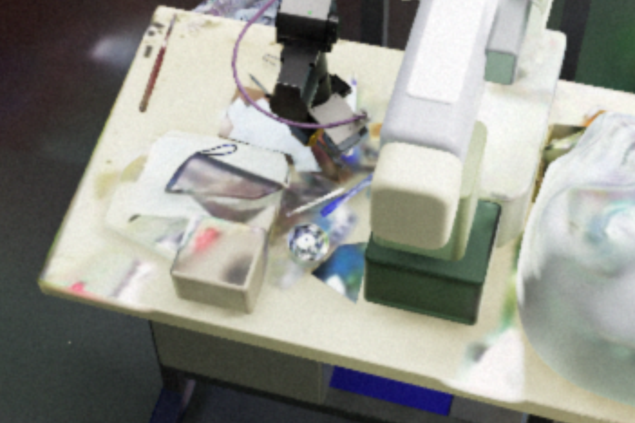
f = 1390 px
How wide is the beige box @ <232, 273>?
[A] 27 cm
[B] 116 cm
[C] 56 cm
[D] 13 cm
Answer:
[D]
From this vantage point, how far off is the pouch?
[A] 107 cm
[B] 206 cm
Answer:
[B]
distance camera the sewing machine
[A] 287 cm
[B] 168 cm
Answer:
[B]
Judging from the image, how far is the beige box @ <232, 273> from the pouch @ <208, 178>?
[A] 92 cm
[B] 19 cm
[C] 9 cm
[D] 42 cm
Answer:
[B]
